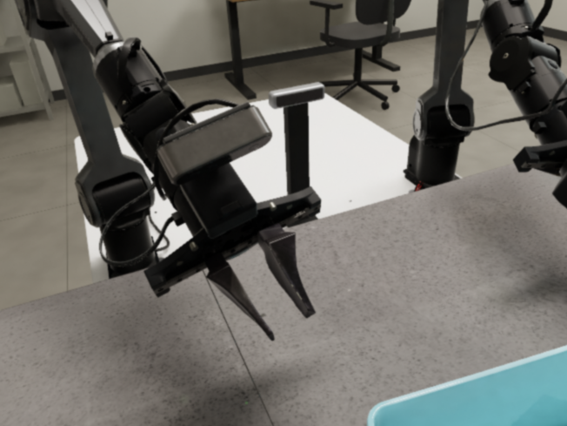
Please estimate how far point (161,125) lies from point (354,274). In mm, please. Leave out the unit.
294
Please estimate how far point (333,137) lies from point (366,125). In mm, please. Leave out the unit.
113
Please estimate how far point (461,90) lies from point (335,398). In mm, please. Leave out the unit.
613
Which of point (161,125) and point (461,90) is at the greater distance from the camera?
point (461,90)
So how far away from us is point (333,137) in this picture in mm? Leave out the unit.
1159
Is the separation between point (459,367) and the camera under 800 mm? True or false?
true
